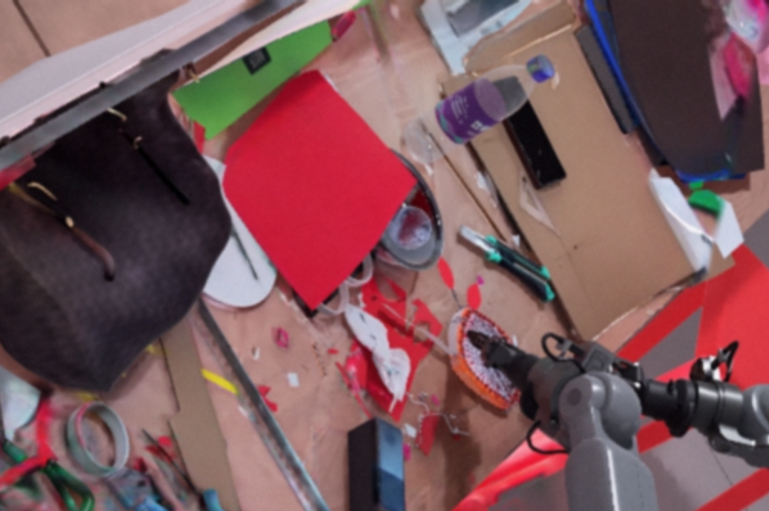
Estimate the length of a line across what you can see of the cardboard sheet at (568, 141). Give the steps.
Physical size ≈ 42.5 cm
Edges: (507, 30), (654, 295)
Apparent size = √((654 − 507)² + (295 − 30)²) = 303 px
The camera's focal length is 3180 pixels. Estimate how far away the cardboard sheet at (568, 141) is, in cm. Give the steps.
Distance from the camera = focal length × physical size ÷ apparent size = 3180 × 42.5 ÷ 303 = 446.0 cm
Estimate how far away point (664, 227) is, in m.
4.57
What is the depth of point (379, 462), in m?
3.72
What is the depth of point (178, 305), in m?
3.52
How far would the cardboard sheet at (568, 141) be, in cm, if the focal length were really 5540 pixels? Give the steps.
Distance from the camera = focal length × physical size ÷ apparent size = 5540 × 42.5 ÷ 303 = 777.1 cm
